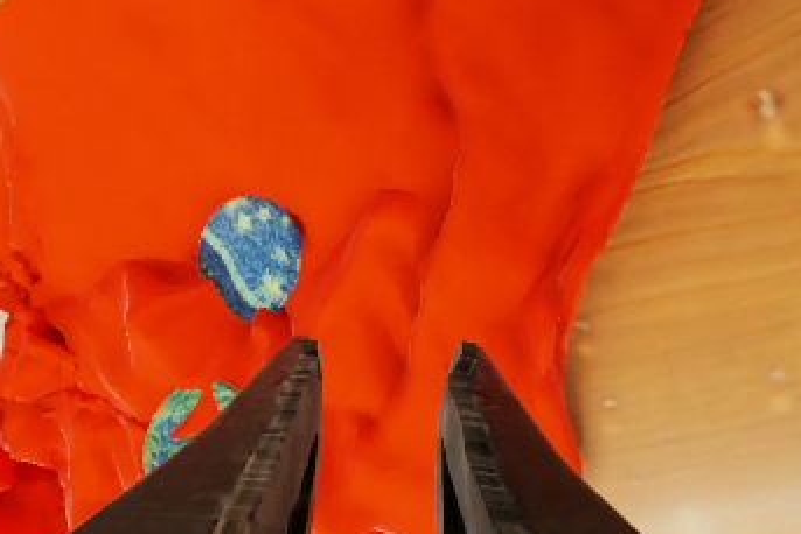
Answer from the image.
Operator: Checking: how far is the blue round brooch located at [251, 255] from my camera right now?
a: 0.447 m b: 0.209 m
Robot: b: 0.209 m
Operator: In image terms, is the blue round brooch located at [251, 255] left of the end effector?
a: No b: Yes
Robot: b: Yes
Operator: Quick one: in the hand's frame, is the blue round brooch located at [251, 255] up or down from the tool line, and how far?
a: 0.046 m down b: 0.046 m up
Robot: a: 0.046 m down
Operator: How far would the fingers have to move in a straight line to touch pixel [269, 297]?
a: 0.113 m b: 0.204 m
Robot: a: 0.113 m
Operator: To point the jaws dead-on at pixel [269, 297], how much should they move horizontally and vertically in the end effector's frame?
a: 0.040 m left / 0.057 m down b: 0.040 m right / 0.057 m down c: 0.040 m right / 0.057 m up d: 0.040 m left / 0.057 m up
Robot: a: 0.040 m left / 0.057 m down
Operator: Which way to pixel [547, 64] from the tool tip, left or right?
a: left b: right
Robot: b: right
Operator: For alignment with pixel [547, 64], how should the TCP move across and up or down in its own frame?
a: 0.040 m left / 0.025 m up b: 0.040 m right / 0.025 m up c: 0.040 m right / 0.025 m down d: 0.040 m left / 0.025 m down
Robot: b: 0.040 m right / 0.025 m up
